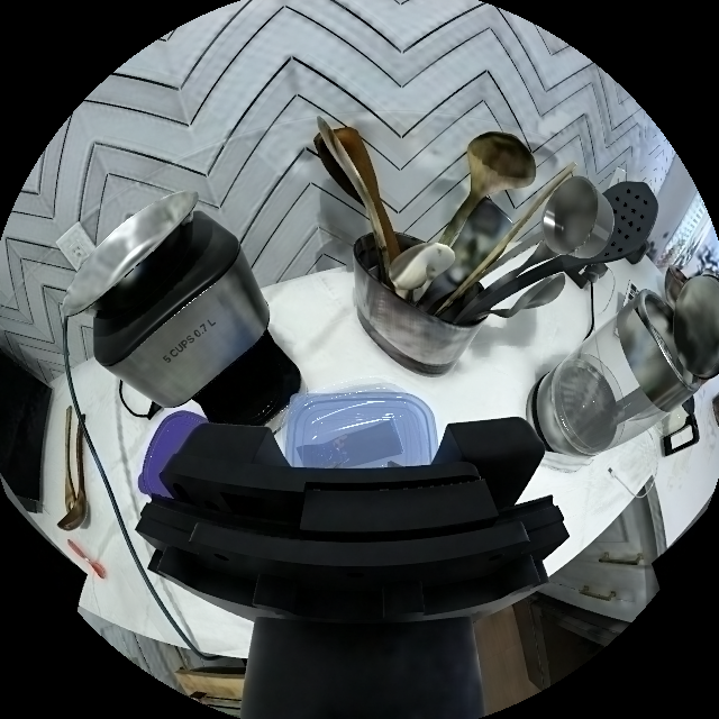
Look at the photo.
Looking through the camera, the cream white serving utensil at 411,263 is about 25.2 centimeters away.
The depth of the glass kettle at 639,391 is 14.1 centimeters.
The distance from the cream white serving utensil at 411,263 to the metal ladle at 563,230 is 15.5 centimeters.
